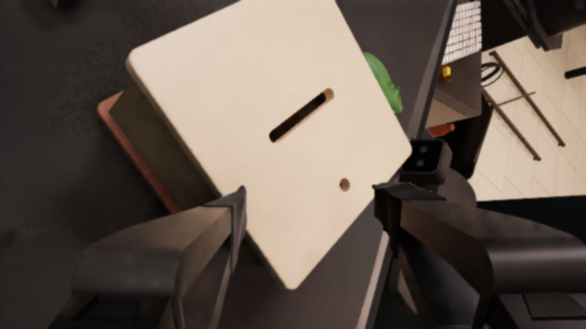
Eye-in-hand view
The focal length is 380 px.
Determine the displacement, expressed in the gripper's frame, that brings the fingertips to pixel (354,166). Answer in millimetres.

It's 34 mm to the right, 28 mm down and 90 mm forward in the gripper's frame.

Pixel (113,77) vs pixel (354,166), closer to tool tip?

Pixel (354,166) is nearer.

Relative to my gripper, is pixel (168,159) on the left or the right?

Going by the photo, left.

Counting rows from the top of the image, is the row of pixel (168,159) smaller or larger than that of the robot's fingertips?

The row number is smaller for pixel (168,159).

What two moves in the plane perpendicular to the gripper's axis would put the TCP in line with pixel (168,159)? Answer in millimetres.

In the end effector's frame, pointing the fingers straight at pixel (168,159) calls for a shift of 83 mm to the left and 17 mm down.

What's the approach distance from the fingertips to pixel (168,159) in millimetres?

Pixel (168,159) is 76 mm ahead.

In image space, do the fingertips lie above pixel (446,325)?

Yes.

